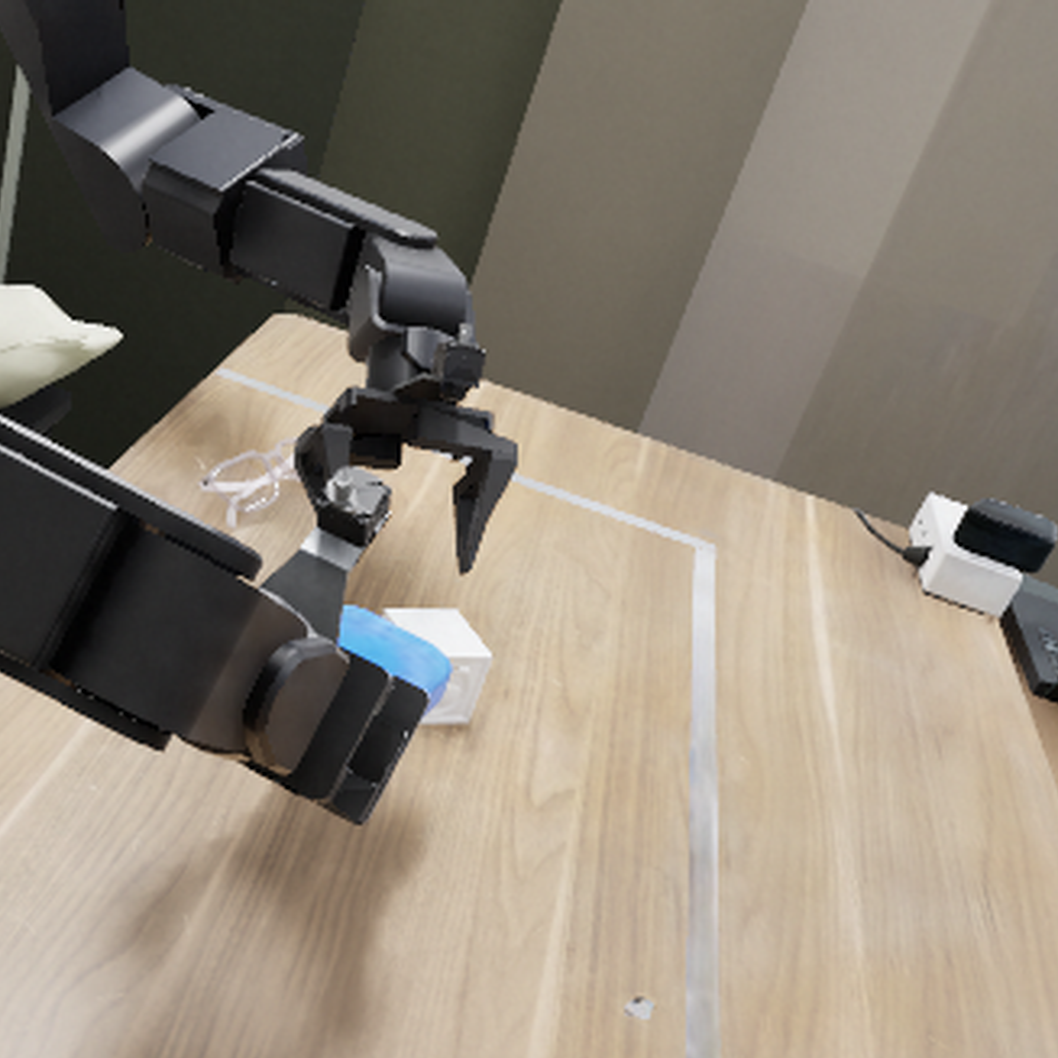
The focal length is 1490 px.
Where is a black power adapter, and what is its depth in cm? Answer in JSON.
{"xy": [991, 525], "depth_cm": 130.1}
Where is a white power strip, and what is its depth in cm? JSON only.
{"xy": [959, 587], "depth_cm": 132.4}
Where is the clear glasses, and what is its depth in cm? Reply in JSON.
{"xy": [244, 480], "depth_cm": 110.4}
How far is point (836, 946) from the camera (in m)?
0.849
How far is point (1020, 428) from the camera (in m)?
2.488
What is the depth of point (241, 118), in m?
1.138
